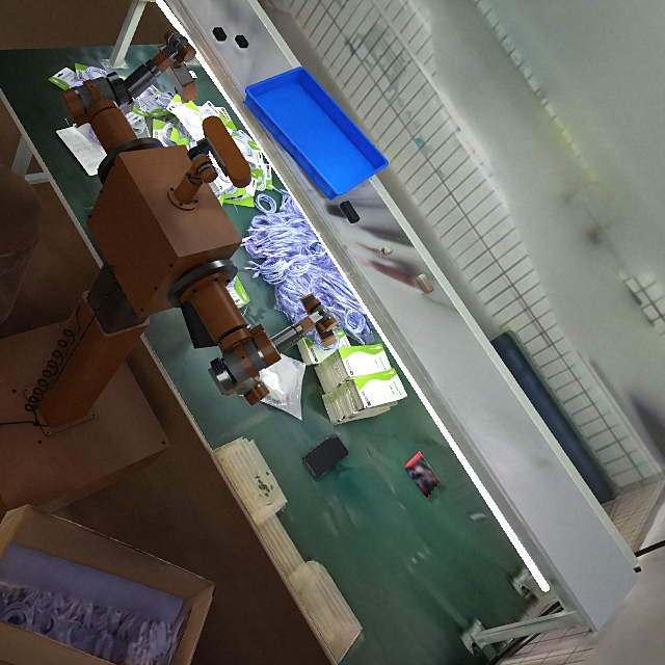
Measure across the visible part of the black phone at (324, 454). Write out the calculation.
True size: about 7.9 cm
Edges: (318, 445), (333, 466)
Apparent size = sqrt((333 - 318)^2 + (466 - 445)^2) = 26 px
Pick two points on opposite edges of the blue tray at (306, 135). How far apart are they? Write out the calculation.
True size: about 41.8 cm
Edges: (268, 78), (360, 182)
Apparent size = sqrt((360 - 268)^2 + (182 - 78)^2) = 139 px
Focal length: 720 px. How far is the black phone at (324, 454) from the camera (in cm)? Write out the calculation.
Depth = focal length * true size / apparent size = 720 * 7.9 / 26 = 218.8 cm
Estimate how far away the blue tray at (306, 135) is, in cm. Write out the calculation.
Depth = focal length * true size / apparent size = 720 * 41.8 / 139 = 216.5 cm
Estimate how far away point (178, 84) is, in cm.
219.6
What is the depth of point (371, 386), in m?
2.247
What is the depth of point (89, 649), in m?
2.130
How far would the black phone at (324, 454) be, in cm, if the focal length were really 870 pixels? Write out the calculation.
Depth = focal length * true size / apparent size = 870 * 7.9 / 26 = 264.3 cm
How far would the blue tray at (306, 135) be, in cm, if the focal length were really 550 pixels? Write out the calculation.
Depth = focal length * true size / apparent size = 550 * 41.8 / 139 = 165.4 cm
